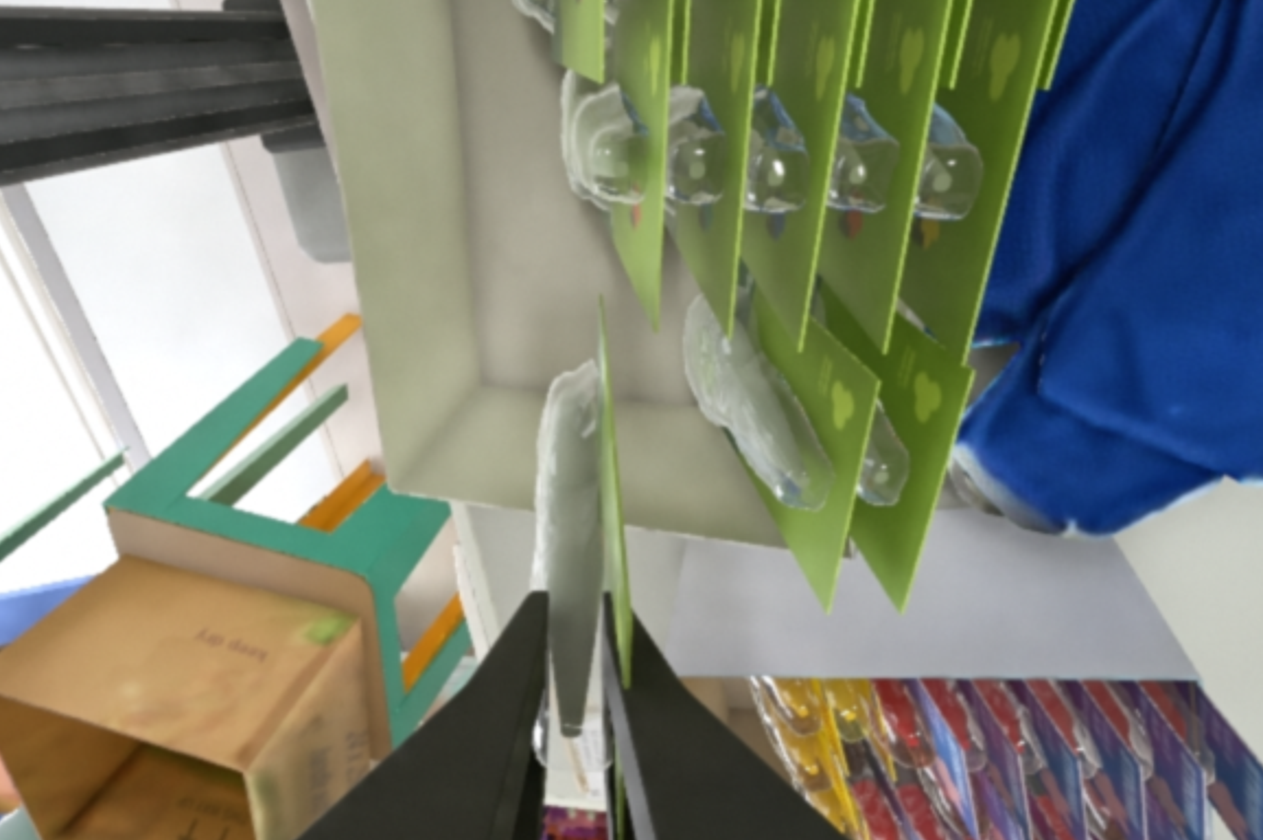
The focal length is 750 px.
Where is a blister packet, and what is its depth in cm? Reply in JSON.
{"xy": [997, 814], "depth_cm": 21.7}
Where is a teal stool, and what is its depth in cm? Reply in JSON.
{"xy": [204, 539], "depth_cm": 78.1}
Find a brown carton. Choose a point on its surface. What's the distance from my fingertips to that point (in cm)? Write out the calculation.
Where the fingertips would meet: pixel (575, 620), depth ≈ 12.3 cm
Brown carton: pixel (149, 701), depth ≈ 66.3 cm
Ahead = object depth − fingertip depth = 66.3 − 12.3 = 54.0 cm
Right of the fingertips ≈ -38.0 cm
Down from the fingertips ≈ 20.3 cm
Distance = √(ahead² + right² + down²) = √(54.0² + (-38.0)² + 20.3²) = 69.1 cm
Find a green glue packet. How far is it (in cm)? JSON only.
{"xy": [609, 171], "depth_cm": 14.3}
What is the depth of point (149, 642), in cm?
72.0
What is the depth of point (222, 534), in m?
0.78
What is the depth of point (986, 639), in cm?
21.8
